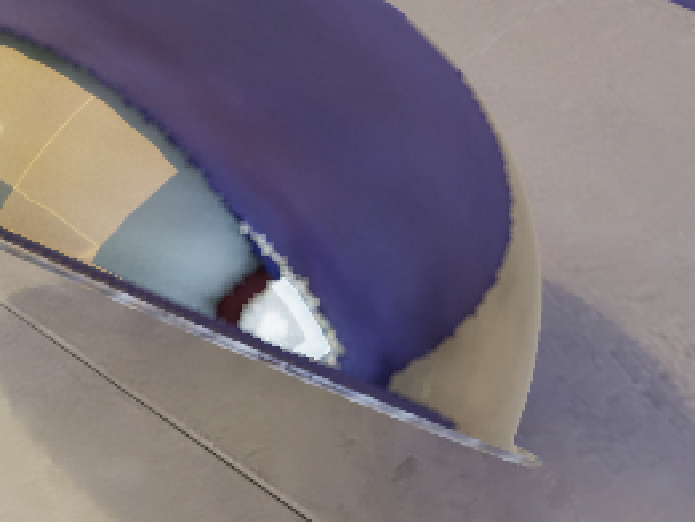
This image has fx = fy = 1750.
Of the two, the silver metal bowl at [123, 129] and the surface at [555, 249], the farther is the surface at [555, 249].
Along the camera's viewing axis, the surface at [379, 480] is 446 mm out.
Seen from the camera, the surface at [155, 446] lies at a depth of 457 mm.
